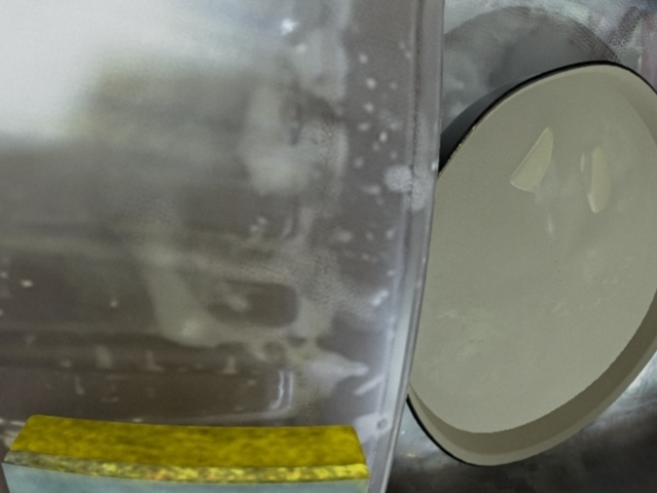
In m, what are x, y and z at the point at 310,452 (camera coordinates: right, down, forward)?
(-0.002, 0.043, 0.097)

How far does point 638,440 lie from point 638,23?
12.14 inches

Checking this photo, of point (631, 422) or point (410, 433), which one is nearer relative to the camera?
point (410, 433)

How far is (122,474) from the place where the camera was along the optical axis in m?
0.08

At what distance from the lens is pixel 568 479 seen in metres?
0.31

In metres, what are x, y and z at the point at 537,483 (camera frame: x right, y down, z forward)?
(0.156, 0.164, 0.304)

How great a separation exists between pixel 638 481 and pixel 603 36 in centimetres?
30.6

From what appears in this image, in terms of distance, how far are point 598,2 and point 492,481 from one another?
1.001 feet

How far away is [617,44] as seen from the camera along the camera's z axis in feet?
0.82

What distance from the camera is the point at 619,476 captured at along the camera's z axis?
305 millimetres

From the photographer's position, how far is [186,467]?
0.09m

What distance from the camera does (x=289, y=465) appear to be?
0.308ft

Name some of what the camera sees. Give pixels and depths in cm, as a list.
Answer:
- frying pan (552, 264): 25.8 cm

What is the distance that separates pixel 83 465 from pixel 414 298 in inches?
3.80

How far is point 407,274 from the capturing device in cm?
13.7

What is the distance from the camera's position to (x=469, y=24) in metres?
0.23
